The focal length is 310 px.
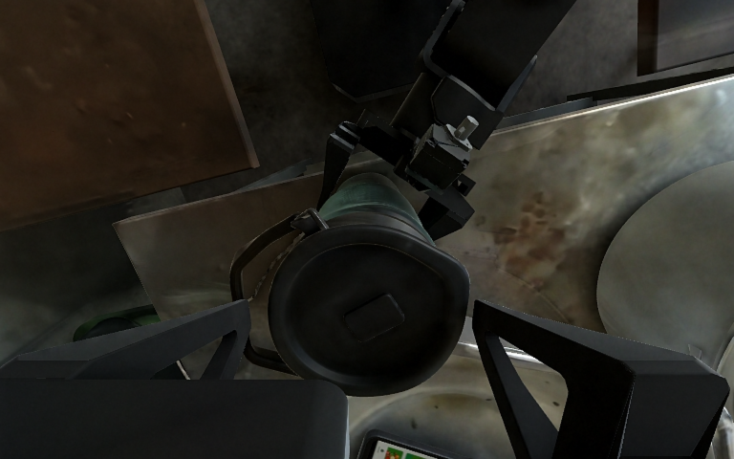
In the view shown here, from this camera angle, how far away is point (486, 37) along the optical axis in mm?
208

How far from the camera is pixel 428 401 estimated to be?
27.2cm

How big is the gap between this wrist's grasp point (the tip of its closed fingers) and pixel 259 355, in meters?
0.080

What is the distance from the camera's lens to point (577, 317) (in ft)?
1.247

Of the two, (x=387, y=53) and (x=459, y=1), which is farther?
(x=387, y=53)

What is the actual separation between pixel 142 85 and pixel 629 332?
2.163ft

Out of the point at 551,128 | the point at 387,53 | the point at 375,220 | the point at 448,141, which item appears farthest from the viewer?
the point at 387,53

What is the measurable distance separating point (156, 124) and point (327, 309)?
464 millimetres

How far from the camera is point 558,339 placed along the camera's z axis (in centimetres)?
8.0

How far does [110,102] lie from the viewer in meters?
0.444

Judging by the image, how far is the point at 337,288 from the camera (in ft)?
0.455

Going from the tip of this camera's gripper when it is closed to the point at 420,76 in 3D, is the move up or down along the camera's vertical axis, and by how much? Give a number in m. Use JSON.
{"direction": "up", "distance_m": 0.153}

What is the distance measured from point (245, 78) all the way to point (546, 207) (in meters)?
1.153

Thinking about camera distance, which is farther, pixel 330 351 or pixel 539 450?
pixel 330 351

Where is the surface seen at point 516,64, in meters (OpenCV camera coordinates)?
(0.102, -0.113, 0.213)

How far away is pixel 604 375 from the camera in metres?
0.066

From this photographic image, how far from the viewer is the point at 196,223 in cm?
34.7

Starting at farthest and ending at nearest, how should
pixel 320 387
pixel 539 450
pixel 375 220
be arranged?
pixel 375 220
pixel 539 450
pixel 320 387

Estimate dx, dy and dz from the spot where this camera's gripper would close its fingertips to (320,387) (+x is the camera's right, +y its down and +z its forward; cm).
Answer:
(-0.6, -0.9, -8.3)

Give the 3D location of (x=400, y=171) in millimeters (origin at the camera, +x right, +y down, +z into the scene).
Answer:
(26, -44, 235)

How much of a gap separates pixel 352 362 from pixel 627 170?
0.353m

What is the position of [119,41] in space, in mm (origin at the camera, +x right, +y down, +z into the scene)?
(-331, -252, 419)

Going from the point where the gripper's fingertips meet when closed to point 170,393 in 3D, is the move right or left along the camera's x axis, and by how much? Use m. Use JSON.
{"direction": "left", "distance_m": 0.033}

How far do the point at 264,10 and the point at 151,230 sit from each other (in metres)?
1.052

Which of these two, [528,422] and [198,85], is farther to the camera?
[198,85]

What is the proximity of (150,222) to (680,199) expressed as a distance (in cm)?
53.4

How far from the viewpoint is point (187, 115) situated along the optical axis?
17.72 inches
